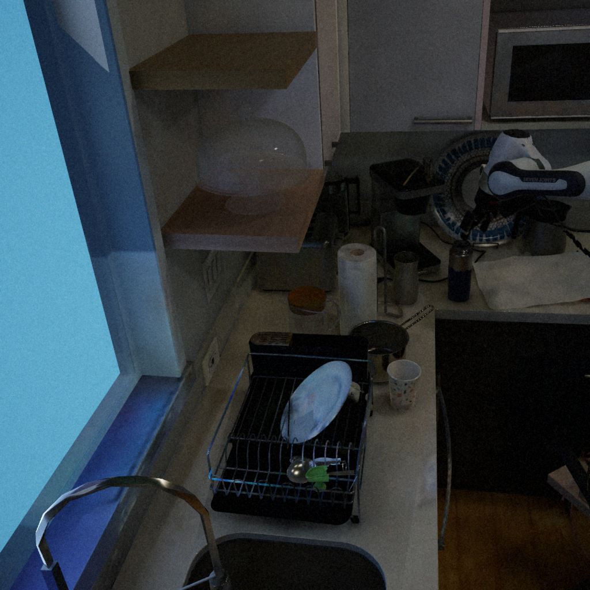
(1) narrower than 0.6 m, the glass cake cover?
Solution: Yes
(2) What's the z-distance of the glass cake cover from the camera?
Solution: Close to 1.40 m.
